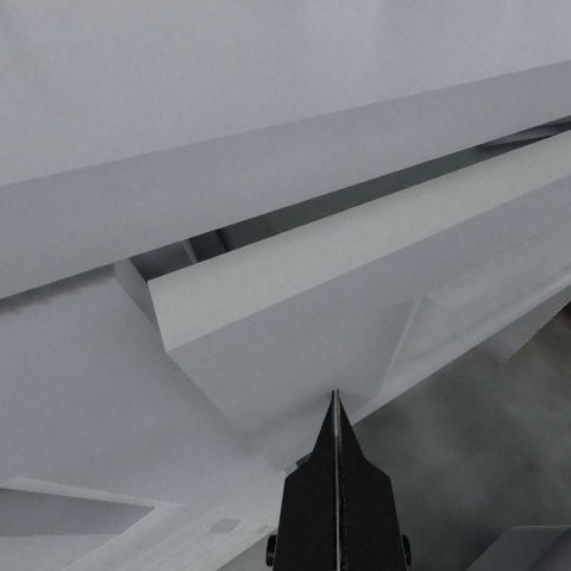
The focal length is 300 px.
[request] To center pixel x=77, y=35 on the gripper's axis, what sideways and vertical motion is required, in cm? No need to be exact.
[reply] left: 7 cm, up: 11 cm
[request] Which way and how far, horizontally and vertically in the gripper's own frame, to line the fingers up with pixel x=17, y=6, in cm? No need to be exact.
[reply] left: 11 cm, up: 12 cm
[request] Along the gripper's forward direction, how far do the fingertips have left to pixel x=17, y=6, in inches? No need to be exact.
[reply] 2 in
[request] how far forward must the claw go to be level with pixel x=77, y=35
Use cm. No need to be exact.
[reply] 2 cm
